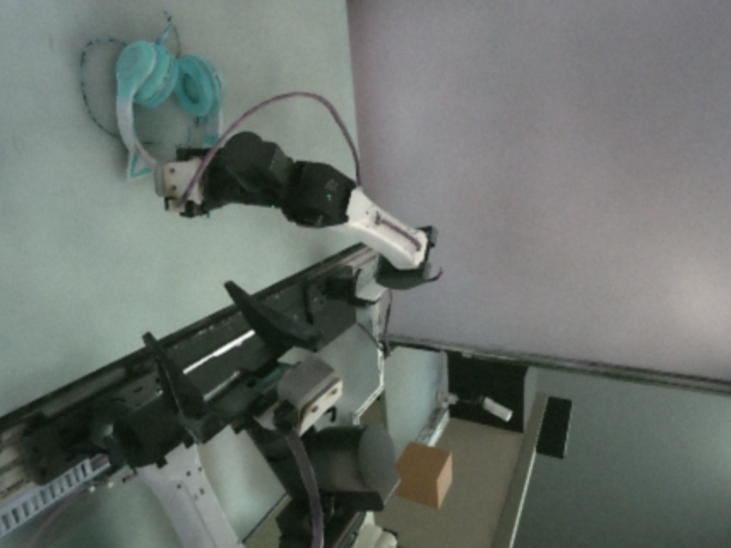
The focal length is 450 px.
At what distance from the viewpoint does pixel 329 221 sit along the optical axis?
61.6 centimetres

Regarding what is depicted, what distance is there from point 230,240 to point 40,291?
34.0 cm

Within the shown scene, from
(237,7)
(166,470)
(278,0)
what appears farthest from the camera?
(278,0)

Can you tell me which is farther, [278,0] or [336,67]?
[336,67]

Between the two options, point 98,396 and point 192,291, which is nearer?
point 98,396

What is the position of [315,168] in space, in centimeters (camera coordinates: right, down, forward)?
(-6.8, -14.2, 59.8)

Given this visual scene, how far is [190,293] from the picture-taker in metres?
0.772

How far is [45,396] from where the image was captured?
58.9 cm

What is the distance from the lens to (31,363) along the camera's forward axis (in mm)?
556

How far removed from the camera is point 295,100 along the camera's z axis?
0.993m

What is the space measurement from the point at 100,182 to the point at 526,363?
110.4cm

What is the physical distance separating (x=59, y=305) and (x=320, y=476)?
0.436 meters

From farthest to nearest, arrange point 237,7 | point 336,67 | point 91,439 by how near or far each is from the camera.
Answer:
point 336,67 → point 237,7 → point 91,439

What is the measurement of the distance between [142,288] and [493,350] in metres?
0.972

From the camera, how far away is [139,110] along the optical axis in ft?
2.179

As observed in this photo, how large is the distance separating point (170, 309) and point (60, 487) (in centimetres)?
28.9

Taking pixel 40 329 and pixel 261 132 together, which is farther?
pixel 261 132

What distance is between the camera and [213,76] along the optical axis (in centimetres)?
68.6

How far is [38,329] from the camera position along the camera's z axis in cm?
56.0

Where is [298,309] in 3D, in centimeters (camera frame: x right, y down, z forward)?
(-16.1, 8.3, 105.7)

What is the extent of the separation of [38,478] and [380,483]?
18.16 inches

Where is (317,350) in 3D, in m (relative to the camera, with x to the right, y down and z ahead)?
(-0.121, 0.189, 1.104)

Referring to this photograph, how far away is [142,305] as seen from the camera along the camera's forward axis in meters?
0.691
